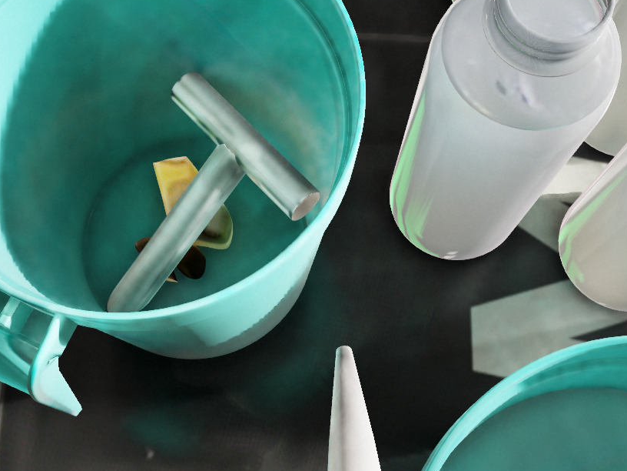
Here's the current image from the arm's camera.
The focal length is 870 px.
Query: In this photo, does the filled translucent bottle at pixel <472, 134> lie less than 600 millimetres from the point the shot was taken from? Reply YES or NO.
Result: YES
Query: In this photo, does the spot at pixel <239, 197> lie less than 1000 millimetres from the point the shot was taken from? Reply YES or NO.
Result: YES
Query: In this photo, does the utensil at pixel <356, 445> lie less than 90 millimetres from the point the shot was taken from? Reply YES or NO.
Result: NO
